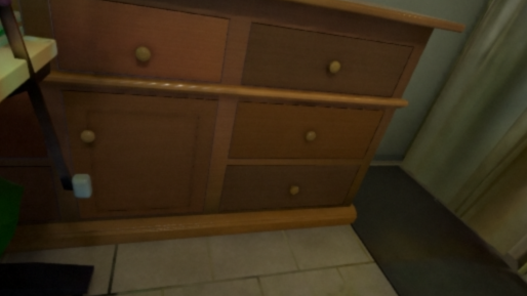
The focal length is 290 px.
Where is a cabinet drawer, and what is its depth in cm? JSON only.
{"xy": [106, 46], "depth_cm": 71.6}
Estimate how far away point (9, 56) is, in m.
0.404
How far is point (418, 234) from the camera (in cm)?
132.4
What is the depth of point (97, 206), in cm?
96.2
